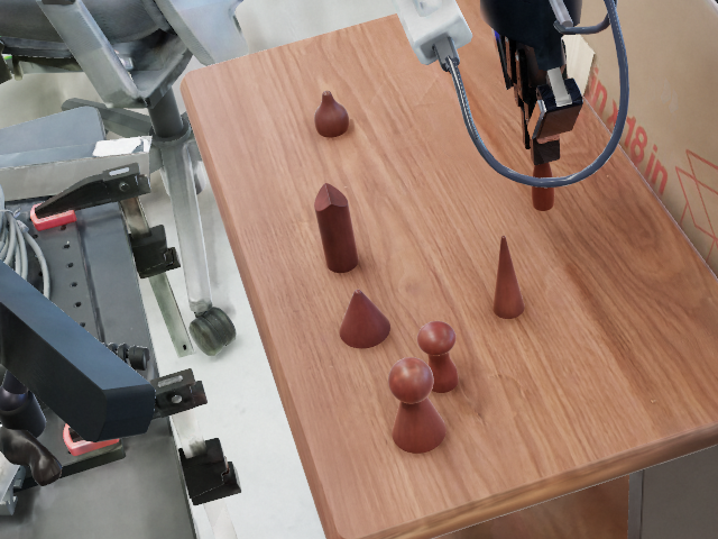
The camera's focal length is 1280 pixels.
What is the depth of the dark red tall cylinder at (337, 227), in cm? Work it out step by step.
Physical span ~ 2.6 cm
Endpoints: (319, 231), (352, 224)
Span in the image = sqrt((352 - 319)**2 + (231 - 224)**2) = 34 px
Depth = focal length * physical span / span in the image = 1280 * 2.6 / 34 = 97.9 cm
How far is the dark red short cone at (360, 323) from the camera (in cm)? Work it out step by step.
Physical span ~ 3.8 cm
Endpoints: (343, 341), (377, 307)
Span in the image = sqrt((377 - 343)**2 + (341 - 307)**2) = 48 px
Depth = focal length * physical span / span in the image = 1280 * 3.8 / 48 = 101.3 cm
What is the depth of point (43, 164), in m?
1.190
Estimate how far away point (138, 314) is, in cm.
106.0
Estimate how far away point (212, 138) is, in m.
1.195
